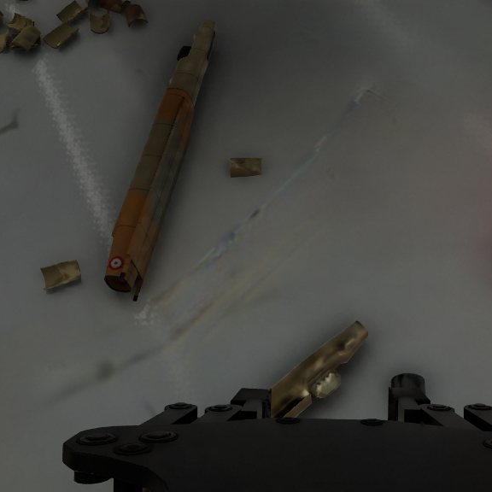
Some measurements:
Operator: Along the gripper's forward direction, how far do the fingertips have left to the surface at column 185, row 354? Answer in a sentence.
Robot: The approach-axis offset between the TCP and the surface at column 185, row 354 is 75 mm.
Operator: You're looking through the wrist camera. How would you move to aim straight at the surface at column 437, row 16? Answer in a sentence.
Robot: The end effector points straight at the surface at column 437, row 16 after shifting 64 mm right and 188 mm up.
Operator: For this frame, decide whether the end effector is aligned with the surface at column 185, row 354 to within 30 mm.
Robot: Nope
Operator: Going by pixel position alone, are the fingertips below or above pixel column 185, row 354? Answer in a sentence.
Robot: In the picture, the fingertips are below pixel column 185, row 354.
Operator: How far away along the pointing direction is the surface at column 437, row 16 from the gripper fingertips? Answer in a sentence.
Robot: The approach-axis offset between the TCP and the surface at column 437, row 16 is 180 mm.
